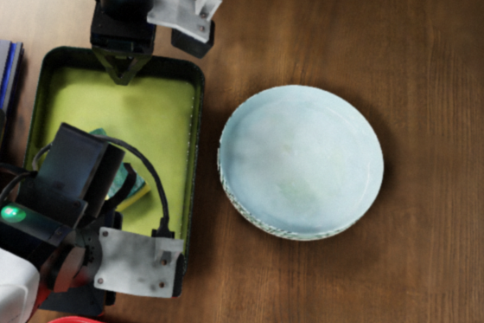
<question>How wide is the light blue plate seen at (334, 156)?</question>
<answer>183 millimetres</answer>
